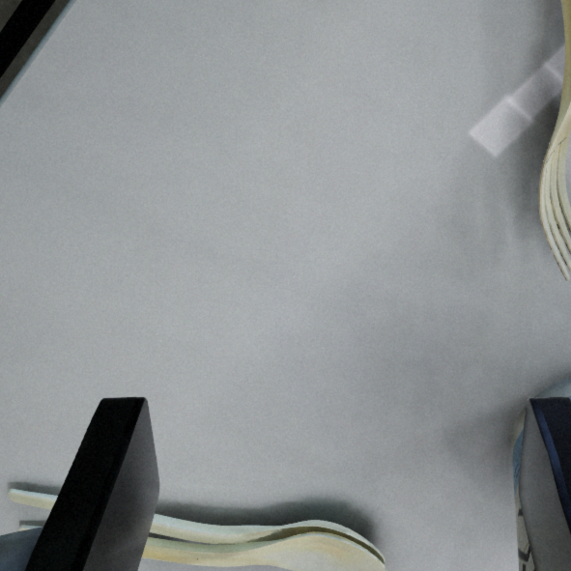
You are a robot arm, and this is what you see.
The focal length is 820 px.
In terms of depth, which comes first from the camera: the cream spoon at x=324, y=564 or point x=531, y=520? Use a full sentence.
Answer: Between the cream spoon at x=324, y=564 and point x=531, y=520, the lens is nearest to point x=531, y=520.
Where along the depth axis is point x=545, y=557, counting from the camera? Use a full sentence.
Answer: The estimated depth of point x=545, y=557 from the camera is 120 mm.
In this picture, how far from the camera is point x=138, y=481? Tell me briefly.
Answer: By my estimate, point x=138, y=481 is 129 mm from the camera.
Depth order question: does point x=553, y=229 come after the black bar at x=32, y=9 going away from the camera? True or false?
Answer: False
